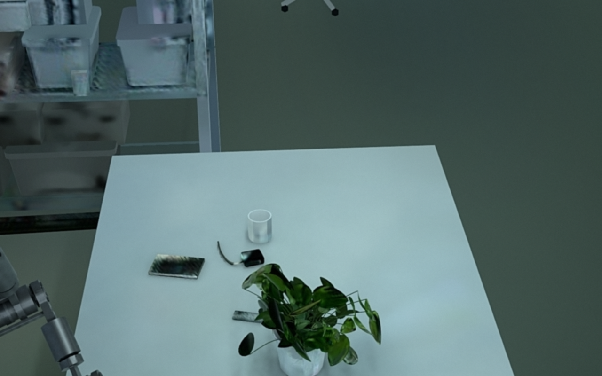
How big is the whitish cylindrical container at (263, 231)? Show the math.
Physical size ≈ 11.4 cm
Opposite edges: (259, 209), (260, 243)
Size in the image = √((260 - 259)² + (243 - 209)²) = 34 px
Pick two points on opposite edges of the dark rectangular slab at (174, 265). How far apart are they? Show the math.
Physical size ≈ 16.1 cm
Opposite edges: (151, 264), (201, 268)
Size in the image = √((201 - 151)² + (268 - 264)²) = 50 px
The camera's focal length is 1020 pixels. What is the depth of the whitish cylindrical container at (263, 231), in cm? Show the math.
Distance = focal length × physical size / size in the image = 1020 × 11.4 / 34 = 342.0 cm
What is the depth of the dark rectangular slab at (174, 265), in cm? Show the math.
Distance = focal length × physical size / size in the image = 1020 × 16.1 / 50 = 328.4 cm
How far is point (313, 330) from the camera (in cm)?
259.8
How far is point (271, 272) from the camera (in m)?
2.659
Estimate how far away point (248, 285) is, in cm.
273.7
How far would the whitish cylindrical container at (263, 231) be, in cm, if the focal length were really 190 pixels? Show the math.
Distance = focal length × physical size / size in the image = 190 × 11.4 / 34 = 63.7 cm
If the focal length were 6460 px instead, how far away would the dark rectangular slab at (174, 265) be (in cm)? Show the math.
Distance = focal length × physical size / size in the image = 6460 × 16.1 / 50 = 2080.1 cm
